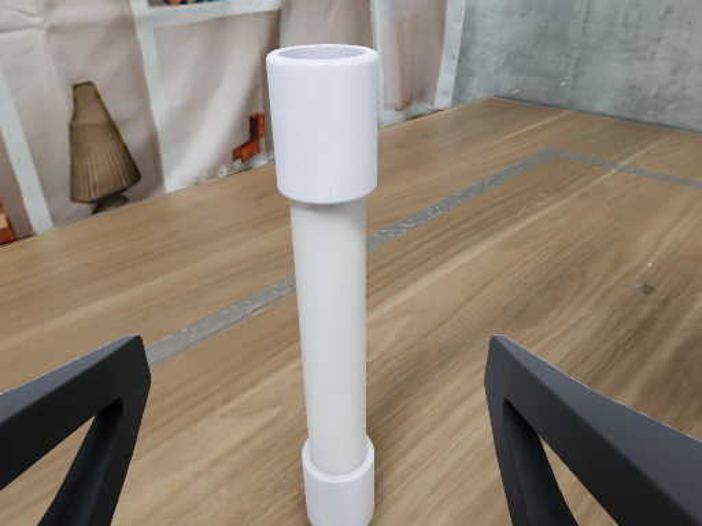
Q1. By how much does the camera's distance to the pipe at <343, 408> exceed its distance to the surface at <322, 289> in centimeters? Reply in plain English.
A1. 2.9 cm behind.

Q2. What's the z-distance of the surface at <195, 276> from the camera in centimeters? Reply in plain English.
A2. The surface at <195, 276> sits about 46.2 cm away.

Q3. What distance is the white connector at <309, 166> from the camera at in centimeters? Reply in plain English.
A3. The depth is 15.8 cm.

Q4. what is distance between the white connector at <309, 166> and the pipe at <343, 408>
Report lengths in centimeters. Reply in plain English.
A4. 10.4 cm or so.

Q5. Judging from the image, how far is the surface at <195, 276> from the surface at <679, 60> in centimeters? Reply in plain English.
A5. The distance is about 75.5 cm.

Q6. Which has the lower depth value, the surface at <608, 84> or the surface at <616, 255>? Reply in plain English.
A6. The surface at <616, 255> is closer.

